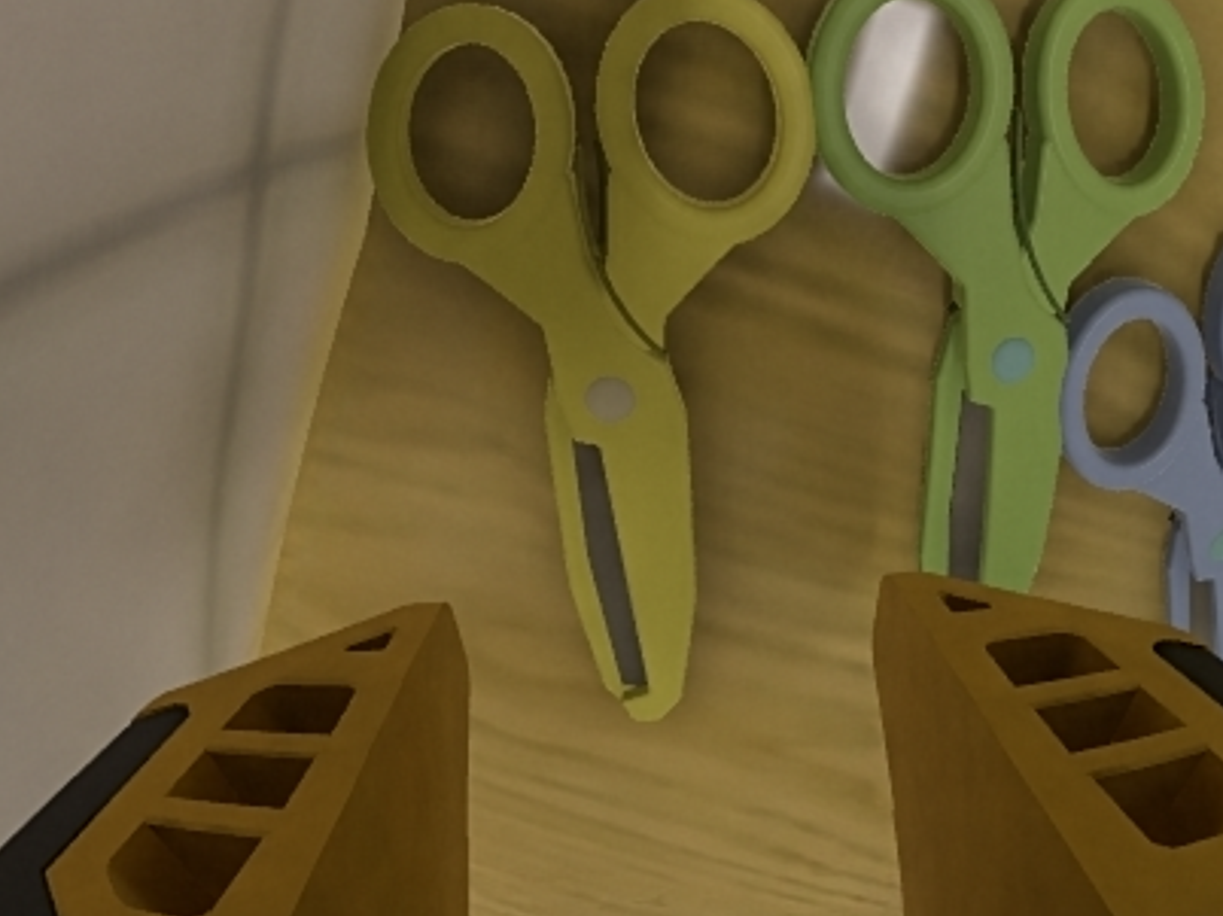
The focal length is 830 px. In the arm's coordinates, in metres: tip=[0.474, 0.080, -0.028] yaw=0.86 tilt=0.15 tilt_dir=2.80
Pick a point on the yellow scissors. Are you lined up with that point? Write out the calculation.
Yellow scissors: at (546, 251)
Going straight down, the gripper lands at: (672, 465)
Gap right in the picture ≈ -0.016 m
Gap up in the picture ≈ 0.035 m
Picture right, in the arm's axes = (cos(yaw), sin(yaw)) = (cos(0.86), sin(0.86)) = (0.652, 0.758)
Picture up, in the arm's axes = (-sin(yaw), cos(yaw)) = (-0.758, 0.652)
Move = gap right × picture right + gap up × picture up = -0.016 × (0.652, 0.758) + 0.035 × (-0.758, 0.652) = (-0.037, 0.011) m
Target = tip + move = (0.474, 0.080) + (-0.037, 0.011) = (0.437, 0.091) m
Length of the move = √((-0.037)² + 0.011²) = 0.039 m
Lined up (within 0.02 m)? 0.039 ≥ 0.02, so no
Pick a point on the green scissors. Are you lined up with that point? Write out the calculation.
Green scissors: at (1066, 220)
Going straight down, the gripper lands at: (672, 465)
Gap right in the picture ≈ 0.061 m
Gap up in the picture ≈ 0.038 m
Picture right, in the arm's axes = (cos(yaw), sin(yaw)) = (cos(0.86), sin(0.86)) = (0.652, 0.758)
Picture up, in the arm's axes = (-sin(yaw), cos(yaw)) = (-0.758, 0.652)
Move = gap right × picture right + gap up × picture up = 0.061 × (0.652, 0.758) + 0.038 × (-0.758, 0.652) = (0.011, 0.071) m
Target = tip + move = (0.474, 0.080) + (0.011, 0.071) = (0.485, 0.151) m
Length of the move = √(0.011² + 0.071²) = 0.072 m
Lined up (within 0.02 m)? 0.072 ≥ 0.02, so no
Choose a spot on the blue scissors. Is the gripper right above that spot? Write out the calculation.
Blue scissors: at (1203, 527)
Going straight down, the gripper lands at: (672, 465)
Gap right in the picture ≈ 0.100 m
Gap up in the picture ≈ -0.020 m
Picture right, in the arm's axes = (cos(yaw), sin(yaw)) = (cos(0.86), sin(0.86)) = (0.652, 0.758)
Picture up, in the arm's axes = (-sin(yaw), cos(yaw)) = (-0.758, 0.652)
Move = gap right × picture right + gap up × picture up = 0.100 × (0.652, 0.758) + (-0.020) × (-0.758, 0.652) = (0.080, 0.063) m
Target = tip + move = (0.474, 0.080) + (0.080, 0.063) = (0.554, 0.143) m
Length of the move = √(0.080² + 0.063²) = 0.102 m
Lined up (within 0.02 m)? 0.102 ≥ 0.02, so no
